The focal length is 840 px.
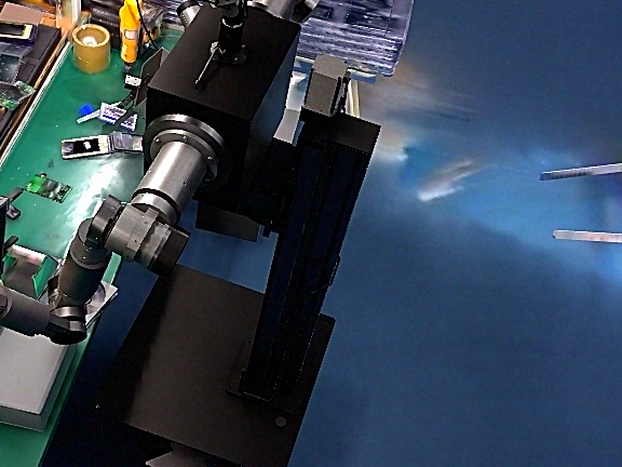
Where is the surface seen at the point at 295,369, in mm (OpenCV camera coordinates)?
(-38, 328, 2020)

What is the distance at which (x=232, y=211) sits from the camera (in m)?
1.514

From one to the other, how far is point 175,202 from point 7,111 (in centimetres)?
84.3

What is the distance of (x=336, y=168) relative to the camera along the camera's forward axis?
150.9cm

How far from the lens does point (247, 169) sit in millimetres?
1477

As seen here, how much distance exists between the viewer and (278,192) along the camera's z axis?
1.539m

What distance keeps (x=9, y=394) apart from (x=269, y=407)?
2.481ft

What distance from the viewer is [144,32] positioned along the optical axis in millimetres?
2186

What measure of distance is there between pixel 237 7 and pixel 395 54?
3.478ft

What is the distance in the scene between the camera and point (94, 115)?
6.771ft

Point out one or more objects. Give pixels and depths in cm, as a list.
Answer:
- tan tube cup (90,57): 213.1 cm

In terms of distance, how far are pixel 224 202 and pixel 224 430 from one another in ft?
2.507

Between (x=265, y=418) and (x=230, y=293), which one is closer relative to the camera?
(x=265, y=418)

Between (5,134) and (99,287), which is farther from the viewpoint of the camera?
(5,134)

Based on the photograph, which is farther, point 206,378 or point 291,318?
point 206,378

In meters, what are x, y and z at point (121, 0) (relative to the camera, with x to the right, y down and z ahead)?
(-0.487, -0.598, 2.157)

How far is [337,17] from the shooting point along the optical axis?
2306mm

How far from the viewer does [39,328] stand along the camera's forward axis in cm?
138.5
